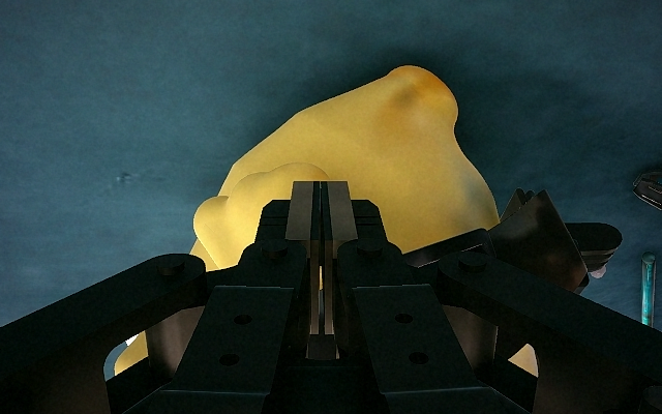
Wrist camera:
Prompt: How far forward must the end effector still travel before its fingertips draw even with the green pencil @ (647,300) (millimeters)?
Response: Approx. 188 millimeters.

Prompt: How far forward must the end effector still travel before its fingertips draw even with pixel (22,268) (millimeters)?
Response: Approx. 169 millimeters.

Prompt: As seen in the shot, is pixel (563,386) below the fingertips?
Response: Yep.

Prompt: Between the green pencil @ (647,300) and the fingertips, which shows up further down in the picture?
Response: In the picture, the green pencil @ (647,300) appears further down.

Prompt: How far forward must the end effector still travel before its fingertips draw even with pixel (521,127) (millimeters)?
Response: Approx. 109 millimeters.

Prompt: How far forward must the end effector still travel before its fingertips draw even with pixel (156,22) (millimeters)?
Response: Approx. 78 millimeters.

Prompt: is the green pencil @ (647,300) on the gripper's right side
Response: Yep

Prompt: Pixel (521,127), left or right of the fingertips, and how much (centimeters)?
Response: Best guess: 8.5 centimeters to the right.

